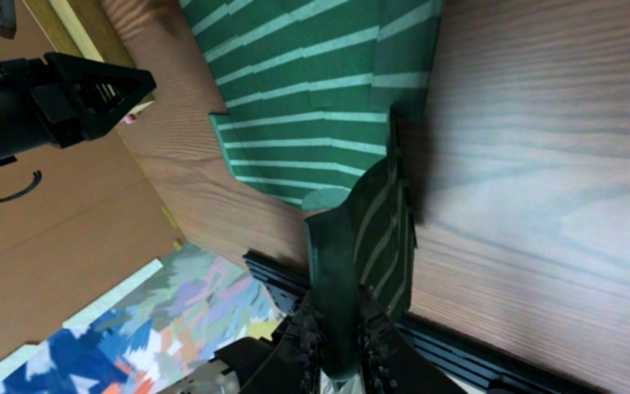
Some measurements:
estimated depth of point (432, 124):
20.0cm
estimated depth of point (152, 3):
33.0cm
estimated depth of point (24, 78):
19.7cm
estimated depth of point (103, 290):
69.5cm
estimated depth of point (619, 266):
17.4cm
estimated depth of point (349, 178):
26.8cm
